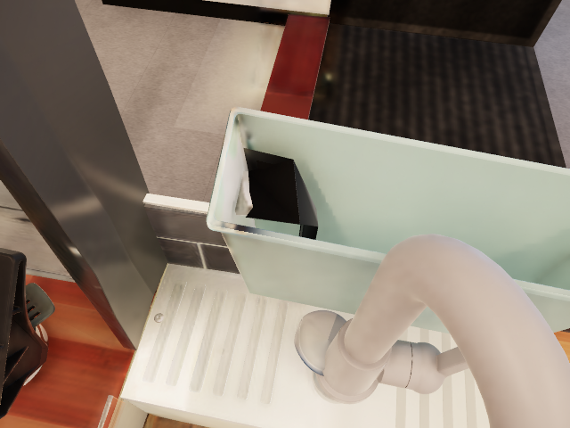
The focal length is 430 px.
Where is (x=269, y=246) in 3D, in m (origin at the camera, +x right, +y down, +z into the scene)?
(-0.008, 0.017, 0.227)

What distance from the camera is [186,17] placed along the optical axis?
1457 millimetres

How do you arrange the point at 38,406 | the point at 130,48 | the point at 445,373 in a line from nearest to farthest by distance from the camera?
the point at 445,373
the point at 38,406
the point at 130,48

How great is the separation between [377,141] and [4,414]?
0.264 metres

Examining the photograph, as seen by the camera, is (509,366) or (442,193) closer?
(509,366)

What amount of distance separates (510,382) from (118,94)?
1317 millimetres

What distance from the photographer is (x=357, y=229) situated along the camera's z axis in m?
0.283

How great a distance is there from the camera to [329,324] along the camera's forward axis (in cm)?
32.3

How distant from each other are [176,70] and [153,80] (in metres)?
0.078

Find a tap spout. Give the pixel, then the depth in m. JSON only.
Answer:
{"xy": [500, 316], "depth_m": 0.124}

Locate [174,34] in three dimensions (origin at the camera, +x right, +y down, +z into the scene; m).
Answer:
(-0.365, -0.591, 1.406)

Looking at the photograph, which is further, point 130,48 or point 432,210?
point 130,48

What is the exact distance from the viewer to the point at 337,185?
25.3 centimetres

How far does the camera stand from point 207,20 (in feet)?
4.759

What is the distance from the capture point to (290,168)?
0.227 m

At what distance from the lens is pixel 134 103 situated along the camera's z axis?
122.8 centimetres

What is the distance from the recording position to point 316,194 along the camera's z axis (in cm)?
26.3

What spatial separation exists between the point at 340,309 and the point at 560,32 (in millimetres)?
1645

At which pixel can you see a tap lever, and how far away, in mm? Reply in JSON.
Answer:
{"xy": [431, 368], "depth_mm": 275}
